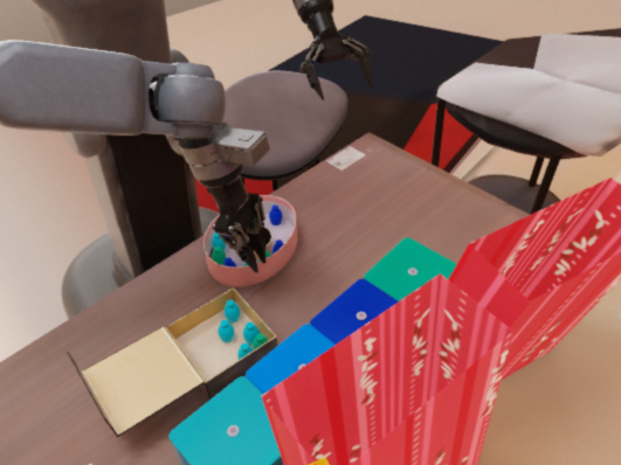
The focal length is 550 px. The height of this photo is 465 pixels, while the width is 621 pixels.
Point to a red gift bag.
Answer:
(516,271)

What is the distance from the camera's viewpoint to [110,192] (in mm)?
1180

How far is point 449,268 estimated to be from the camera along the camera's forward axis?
2.841ft

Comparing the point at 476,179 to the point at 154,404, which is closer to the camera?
the point at 154,404

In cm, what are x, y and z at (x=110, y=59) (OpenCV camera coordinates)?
(-23.5, -20.4, 65.4)

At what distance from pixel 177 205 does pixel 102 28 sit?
19.86 inches

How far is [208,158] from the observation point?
0.752 m

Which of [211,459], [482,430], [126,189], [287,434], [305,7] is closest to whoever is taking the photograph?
[287,434]

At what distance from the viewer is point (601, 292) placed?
2.194ft

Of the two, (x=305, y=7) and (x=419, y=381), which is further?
(x=305, y=7)

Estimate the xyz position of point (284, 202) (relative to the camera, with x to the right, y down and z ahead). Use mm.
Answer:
(-51, -59, 1099)

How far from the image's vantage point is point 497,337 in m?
0.518

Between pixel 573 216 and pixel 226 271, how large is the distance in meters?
0.569

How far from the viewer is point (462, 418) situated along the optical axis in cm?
53.7

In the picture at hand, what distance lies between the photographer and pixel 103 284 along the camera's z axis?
5.031 ft

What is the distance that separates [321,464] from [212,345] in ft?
1.676

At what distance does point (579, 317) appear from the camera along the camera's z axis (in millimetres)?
717

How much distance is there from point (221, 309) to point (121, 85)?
0.420 meters
